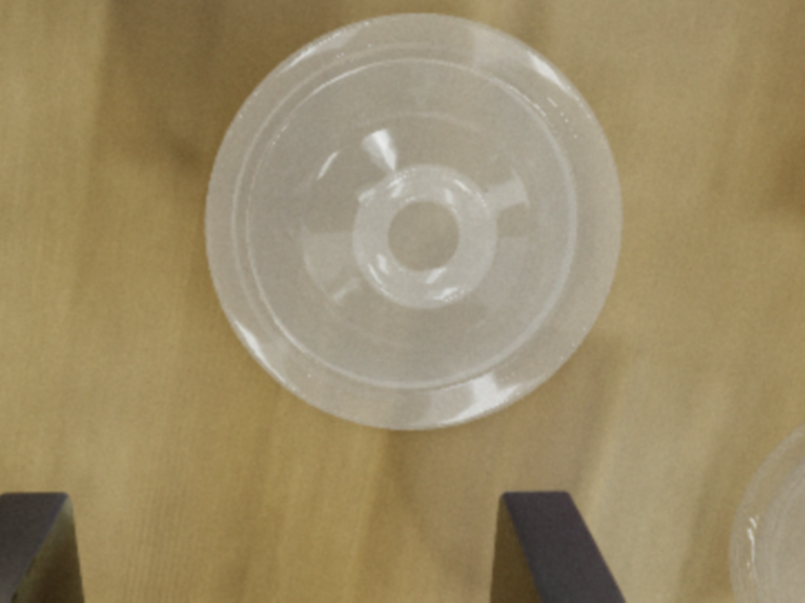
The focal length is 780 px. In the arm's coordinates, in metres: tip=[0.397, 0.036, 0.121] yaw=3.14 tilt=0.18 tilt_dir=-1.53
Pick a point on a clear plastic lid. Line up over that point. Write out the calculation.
Clear plastic lid: at (409, 151)
Spot straight below the gripper: (304, 365)
Gap right in the picture: about 0.022 m
Gap up in the picture: about 0.048 m
Picture right, in the arm's axes = (cos(yaw), sin(yaw)) = (cos(3.14), sin(3.14)) = (-1.000, 0.002)
Picture up, in the arm's axes = (-sin(yaw), cos(yaw)) = (-0.002, -1.000)
Move = gap right * picture right + gap up * picture up = 0.022 * (-1.000, 0.002) + 0.048 * (-0.002, -1.000) = (-0.022, -0.048) m
Target = tip + move = (0.397, 0.036) + (-0.022, -0.048) = (0.375, -0.012) m
Distance to move = sqrt((-0.022)^2 + (-0.048)^2) = 0.053 m
Lined up before moving (within 0.02 m)? 0.053 >= 0.02, so no
